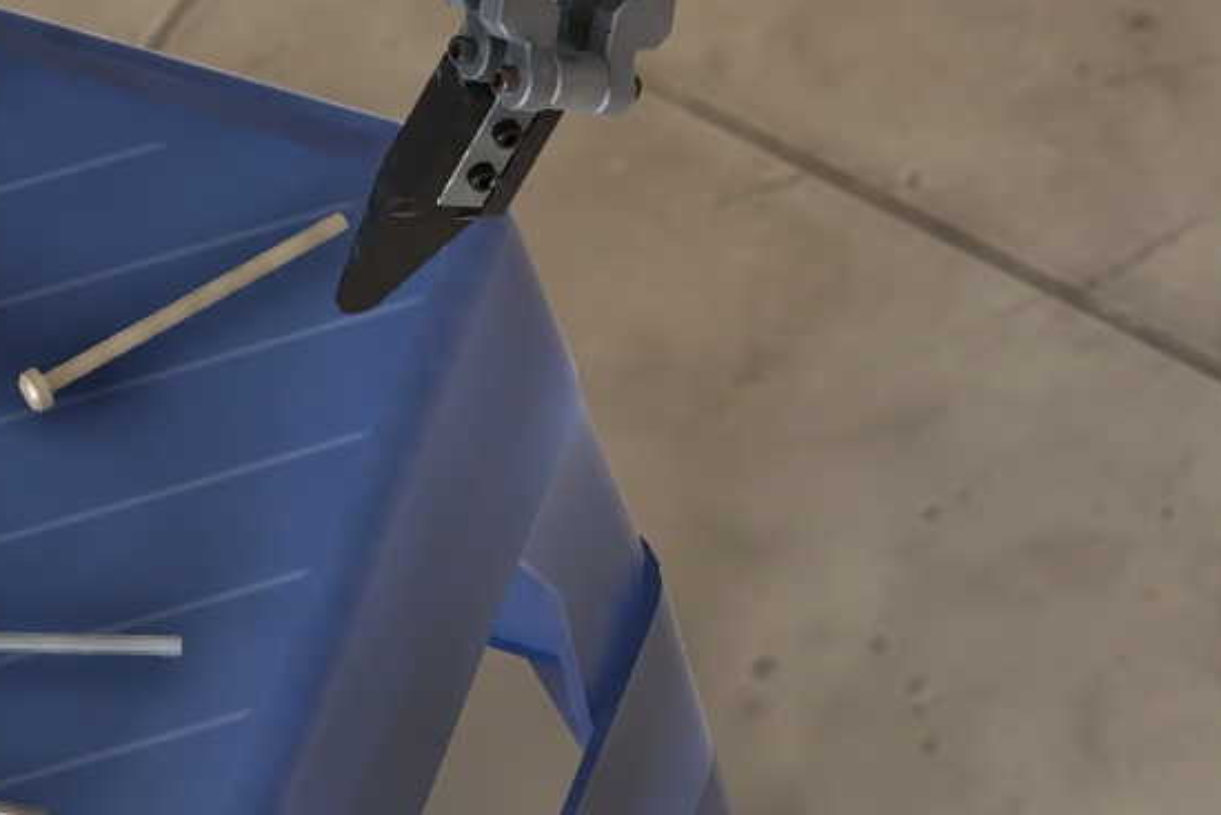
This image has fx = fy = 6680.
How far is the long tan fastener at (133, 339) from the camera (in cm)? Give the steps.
True size ~ 6.5 cm
Endpoints: (24, 395), (321, 244)
Apparent size = sqrt((321 - 24)**2 + (395 - 244)**2) = 333 px
Distance from the camera = focal length * true size / apparent size = 6680 * 6.5 / 333 = 130.4 cm
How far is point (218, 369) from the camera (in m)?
1.26
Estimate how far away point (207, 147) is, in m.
1.28
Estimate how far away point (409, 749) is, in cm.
127.7
